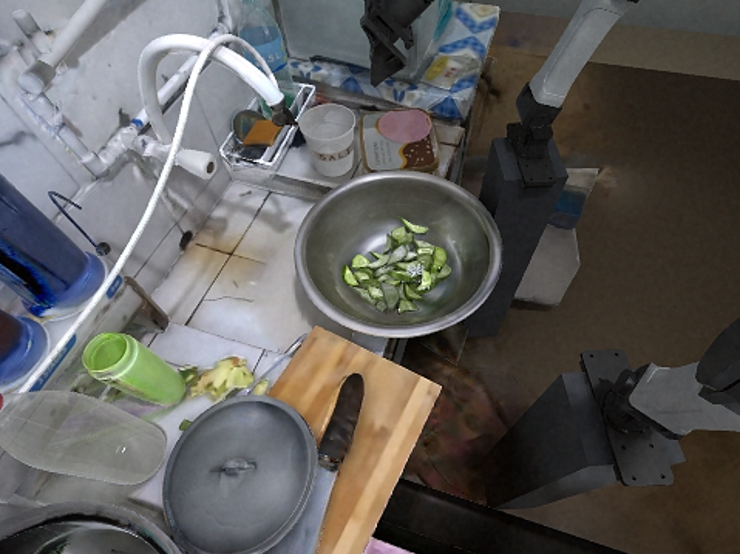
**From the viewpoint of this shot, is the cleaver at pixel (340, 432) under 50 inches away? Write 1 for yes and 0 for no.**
1

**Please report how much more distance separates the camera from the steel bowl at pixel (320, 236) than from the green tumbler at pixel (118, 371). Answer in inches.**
8.8 inches

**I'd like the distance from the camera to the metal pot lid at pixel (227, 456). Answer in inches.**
23.3 inches

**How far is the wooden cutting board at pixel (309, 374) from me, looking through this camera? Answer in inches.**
26.9 inches

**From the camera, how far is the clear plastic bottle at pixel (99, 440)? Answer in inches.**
19.4 inches

